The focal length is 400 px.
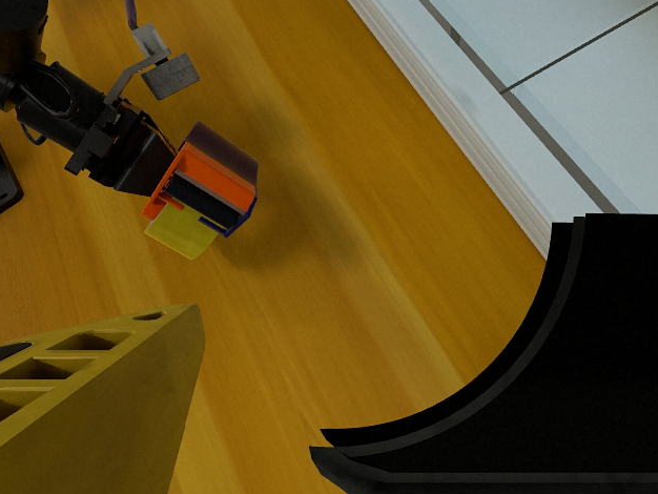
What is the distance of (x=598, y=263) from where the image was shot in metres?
0.015

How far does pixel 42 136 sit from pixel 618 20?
0.458 meters

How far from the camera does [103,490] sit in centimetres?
6.2

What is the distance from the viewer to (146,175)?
1.124 feet

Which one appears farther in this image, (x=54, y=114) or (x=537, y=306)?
(x=54, y=114)

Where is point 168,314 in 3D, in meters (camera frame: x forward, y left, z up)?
(0.089, 0.036, -0.015)

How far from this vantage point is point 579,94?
273 millimetres

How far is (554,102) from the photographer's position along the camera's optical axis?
0.275m

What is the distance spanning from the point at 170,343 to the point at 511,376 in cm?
8.2

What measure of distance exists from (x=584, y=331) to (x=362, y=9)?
0.414 m

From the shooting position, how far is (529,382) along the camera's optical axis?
16 millimetres

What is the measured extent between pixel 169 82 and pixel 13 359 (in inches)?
12.45

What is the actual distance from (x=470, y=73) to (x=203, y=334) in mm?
265

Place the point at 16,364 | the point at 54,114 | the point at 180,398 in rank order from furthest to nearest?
the point at 54,114, the point at 180,398, the point at 16,364

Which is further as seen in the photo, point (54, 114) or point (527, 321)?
point (54, 114)

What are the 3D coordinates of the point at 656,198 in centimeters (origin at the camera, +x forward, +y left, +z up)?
(24.4, -20.1, 3.0)

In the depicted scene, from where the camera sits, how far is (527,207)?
26.6 centimetres

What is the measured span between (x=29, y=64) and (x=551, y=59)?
36.8 cm

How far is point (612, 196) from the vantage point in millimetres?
261

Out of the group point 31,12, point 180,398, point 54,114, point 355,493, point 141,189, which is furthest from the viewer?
point 141,189

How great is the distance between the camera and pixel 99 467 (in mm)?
61

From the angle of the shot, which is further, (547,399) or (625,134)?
(625,134)

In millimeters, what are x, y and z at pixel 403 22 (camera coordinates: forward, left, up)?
(306, -57, 173)
